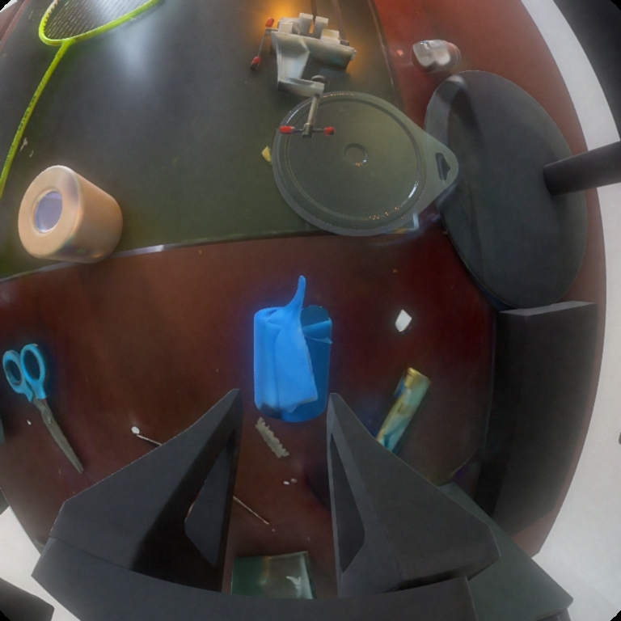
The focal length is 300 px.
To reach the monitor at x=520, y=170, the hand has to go right.
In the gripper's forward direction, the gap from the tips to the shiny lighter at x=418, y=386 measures 9.0 cm.
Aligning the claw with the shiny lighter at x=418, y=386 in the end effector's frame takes 9.9 cm right and 7.7 cm down.
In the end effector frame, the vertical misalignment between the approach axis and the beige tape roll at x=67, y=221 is 6.8 cm up.
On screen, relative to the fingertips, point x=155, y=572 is lower.
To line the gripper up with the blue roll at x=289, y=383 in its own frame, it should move 0.1 cm left and 2.8 cm down.
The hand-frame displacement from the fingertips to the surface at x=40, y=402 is 23.3 cm left, 7.5 cm down and 4.8 cm forward.
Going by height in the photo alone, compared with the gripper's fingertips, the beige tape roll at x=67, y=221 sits higher.
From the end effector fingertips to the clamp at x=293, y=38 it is 25.9 cm.
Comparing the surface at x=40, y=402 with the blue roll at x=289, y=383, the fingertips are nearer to the blue roll at x=289, y=383.
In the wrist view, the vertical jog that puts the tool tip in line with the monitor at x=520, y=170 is 10.3 cm up.
